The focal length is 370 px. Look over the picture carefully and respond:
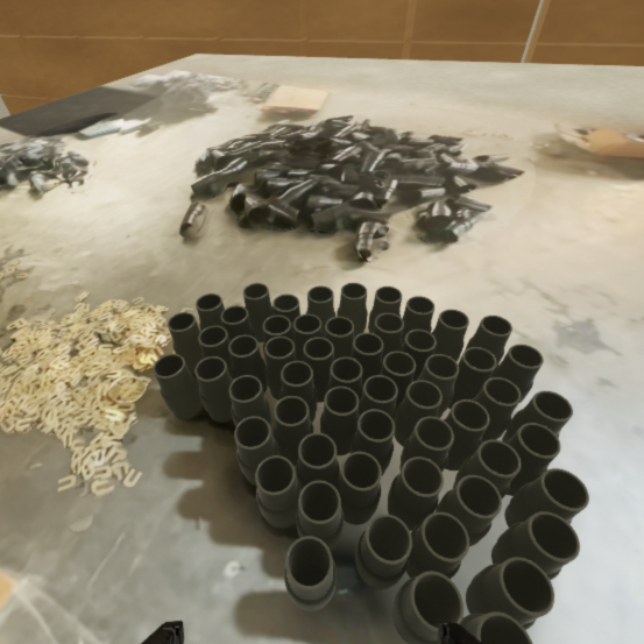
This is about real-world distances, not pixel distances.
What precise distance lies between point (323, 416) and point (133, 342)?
188 millimetres

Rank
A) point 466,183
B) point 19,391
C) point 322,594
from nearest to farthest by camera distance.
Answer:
1. point 322,594
2. point 19,391
3. point 466,183

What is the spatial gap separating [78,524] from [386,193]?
463 mm

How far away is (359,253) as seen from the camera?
41.3 centimetres

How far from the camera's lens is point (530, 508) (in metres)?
0.195

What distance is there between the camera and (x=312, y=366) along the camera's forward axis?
0.821 feet

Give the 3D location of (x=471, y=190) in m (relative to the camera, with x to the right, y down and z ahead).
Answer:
(0.192, -0.170, 0.497)

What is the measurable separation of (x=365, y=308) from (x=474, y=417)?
118 mm

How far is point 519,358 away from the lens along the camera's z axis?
26.2 centimetres

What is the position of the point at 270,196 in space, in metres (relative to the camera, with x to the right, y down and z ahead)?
(-0.069, -0.167, 0.495)

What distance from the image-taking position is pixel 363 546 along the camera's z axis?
174mm

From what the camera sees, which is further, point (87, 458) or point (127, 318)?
point (127, 318)

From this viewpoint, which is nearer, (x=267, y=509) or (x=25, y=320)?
(x=267, y=509)

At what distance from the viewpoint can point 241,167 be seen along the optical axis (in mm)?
569

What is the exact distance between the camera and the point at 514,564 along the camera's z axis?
0.545 ft

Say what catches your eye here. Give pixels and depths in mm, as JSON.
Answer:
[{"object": "upright dark grey fitting", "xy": [325, 512], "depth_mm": 212}]

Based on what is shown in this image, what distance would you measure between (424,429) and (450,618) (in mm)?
90

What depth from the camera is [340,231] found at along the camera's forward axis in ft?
1.492
